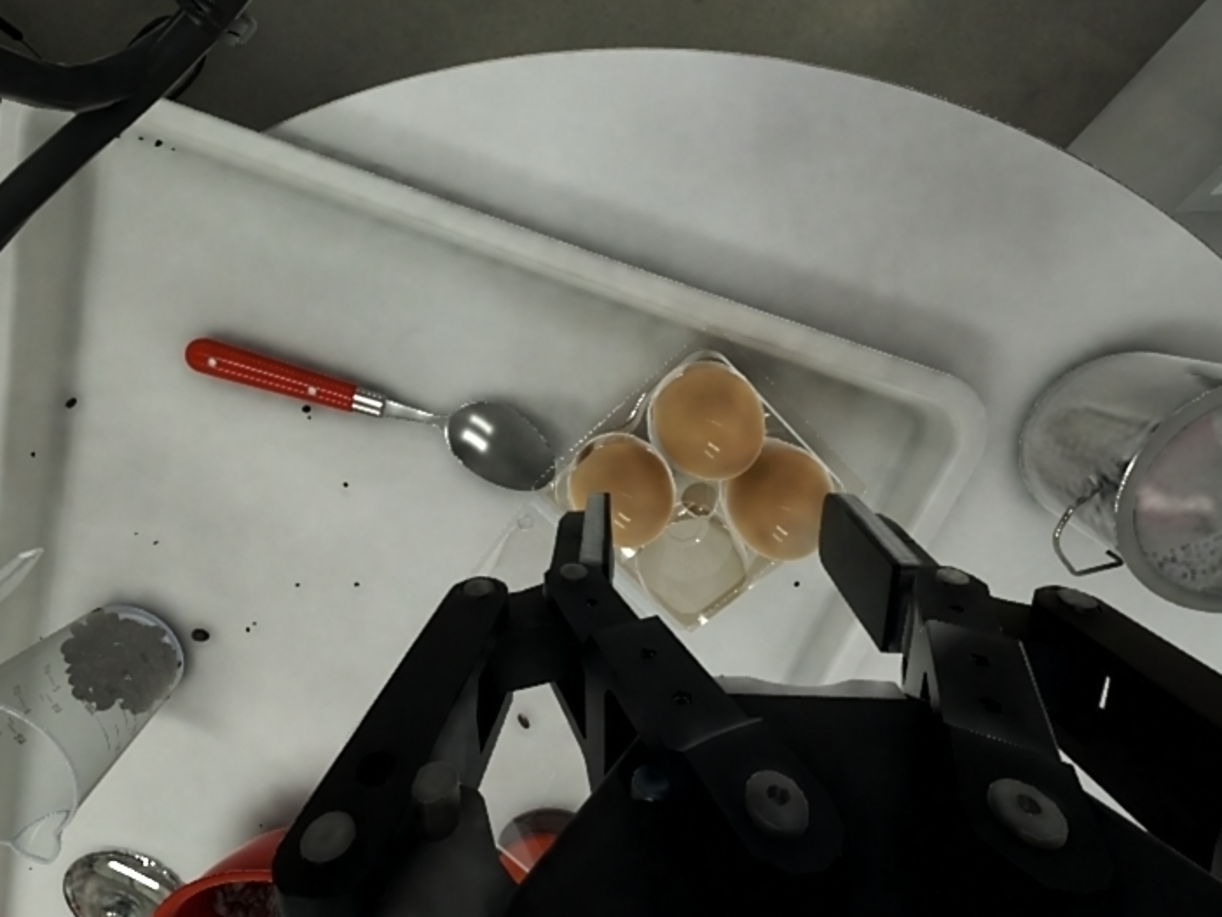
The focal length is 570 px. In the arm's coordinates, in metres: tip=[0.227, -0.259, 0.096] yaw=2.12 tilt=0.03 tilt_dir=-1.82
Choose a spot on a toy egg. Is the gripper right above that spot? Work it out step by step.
Toy egg: pixel (727, 421)
Going straight down, the gripper lands at: (683, 444)
Error right in the picture ≈ 0.016 m
Error up in the picture ≈ 0.010 m
Picture right, in the arm's axes = (cos(yaw), sin(yaw)) = (cos(2.12), sin(2.12)) = (-0.522, 0.853)
Picture up, in the arm's axes = (-sin(yaw), cos(yaw)) = (-0.853, -0.522)
Move = error right × picture right + error up × picture up = 0.016 × (-0.522, 0.853) + 0.010 × (-0.853, -0.522) = (-0.017, 0.008) m
Target = tip + move = (0.227, -0.259) + (-0.017, 0.008) = (0.210, -0.251) m
Distance to move = √((-0.017)² + 0.008²) = 0.019 m
Lined up (within 0.02 m)? 0.019 < 0.02, so yes
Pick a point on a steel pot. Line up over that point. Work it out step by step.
Steel pot: pixel (1098, 397)
Going straight down, the gripper lands at: (683, 444)
Error right in the picture ≈ 0.180 m
Error up in the picture ≈ 0.009 m
Picture right, in the arm's axes = (cos(yaw), sin(yaw)) = (cos(2.12), sin(2.12)) = (-0.522, 0.853)
Picture up, in the arm's axes = (-sin(yaw), cos(yaw)) = (-0.853, -0.522)
Move = error right × picture right + error up × picture up = 0.180 × (-0.522, 0.853) + 0.009 × (-0.853, -0.522) = (-0.102, 0.149) m
Target = tip + move = (0.227, -0.259) + (-0.102, 0.149) = (0.125, -0.110) m
Distance to move = √((-0.102)² + 0.149²) = 0.181 m
Already lined up (within 0.02 m)? 0.181 ≥ 0.02, so no
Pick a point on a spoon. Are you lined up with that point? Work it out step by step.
Spoon: pixel (515, 467)
Going straight down, the gripper lands at: (683, 444)
Error right in the picture ≈ -0.074 m
Error up in the picture ≈ -0.030 m
Picture right, in the arm's axes = (cos(yaw), sin(yaw)) = (cos(2.12), sin(2.12)) = (-0.522, 0.853)
Picture up, in the arm's axes = (-sin(yaw), cos(yaw)) = (-0.853, -0.522)
Move = error right × picture right + error up × picture up = -0.074 × (-0.522, 0.853) + (-0.030) × (-0.853, -0.522) = (0.064, -0.047) m
Target = tip + move = (0.227, -0.259) + (0.064, -0.047) = (0.291, -0.306) m
Distance to move = √(0.064² + (-0.047)²) = 0.079 m
Lined up (within 0.02 m)? 0.079 ≥ 0.02, so no
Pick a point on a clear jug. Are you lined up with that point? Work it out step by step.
Clear jug: pixel (32, 748)
Going straight down, the gripper lands at: (683, 444)
Error right in the picture ≈ -0.335 m
Error up in the picture ≈ -0.180 m
Picture right, in the arm's axes = (cos(yaw), sin(yaw)) = (cos(2.12), sin(2.12)) = (-0.522, 0.853)
Picture up, in the arm's axes = (-sin(yaw), cos(yaw)) = (-0.853, -0.522)
Move = error right × picture right + error up × picture up = -0.335 × (-0.522, 0.853) + (-0.180) × (-0.853, -0.522) = (0.328, -0.192) m
Target = tip + move = (0.227, -0.259) + (0.328, -0.192) = (0.555, -0.451) m
Distance to move = √(0.328² + (-0.192)²) = 0.380 m
Lined up (within 0.02 m)? 0.380 ≥ 0.02, so no
